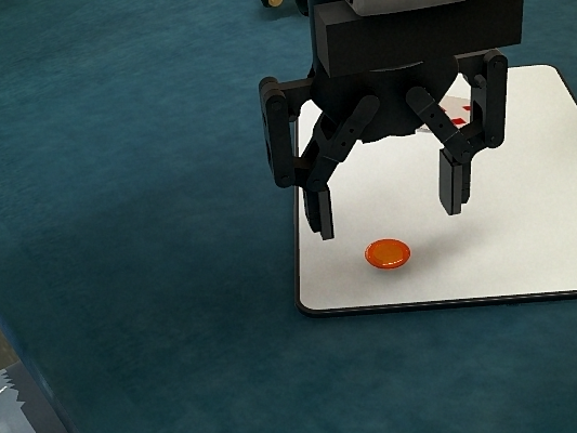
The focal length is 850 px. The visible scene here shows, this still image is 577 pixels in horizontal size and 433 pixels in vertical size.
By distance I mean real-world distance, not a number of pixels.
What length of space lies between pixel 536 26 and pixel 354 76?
1.412 feet

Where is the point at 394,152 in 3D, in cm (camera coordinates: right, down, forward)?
(8.1, -4.9, 64.9)

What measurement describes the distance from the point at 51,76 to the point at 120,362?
0.44 metres

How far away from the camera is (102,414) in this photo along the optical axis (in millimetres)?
466

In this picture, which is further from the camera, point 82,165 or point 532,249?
point 82,165

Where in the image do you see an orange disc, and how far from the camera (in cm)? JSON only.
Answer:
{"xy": [376, 252], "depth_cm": 53.5}

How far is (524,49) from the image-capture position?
78.2 cm

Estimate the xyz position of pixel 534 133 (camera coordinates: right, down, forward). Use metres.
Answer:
(0.188, -0.063, 0.650)

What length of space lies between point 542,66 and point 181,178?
331 mm

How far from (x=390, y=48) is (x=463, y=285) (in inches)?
7.49

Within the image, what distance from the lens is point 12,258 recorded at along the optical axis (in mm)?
596

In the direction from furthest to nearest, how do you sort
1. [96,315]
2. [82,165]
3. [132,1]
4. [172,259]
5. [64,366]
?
[132,1], [82,165], [172,259], [96,315], [64,366]

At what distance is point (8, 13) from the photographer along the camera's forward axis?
100.8 cm

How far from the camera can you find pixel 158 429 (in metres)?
0.45

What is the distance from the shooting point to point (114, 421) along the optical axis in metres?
0.46

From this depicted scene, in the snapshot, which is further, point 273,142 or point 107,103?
point 107,103

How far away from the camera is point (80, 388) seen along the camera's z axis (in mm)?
484

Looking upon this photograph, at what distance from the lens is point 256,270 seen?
21.90 inches
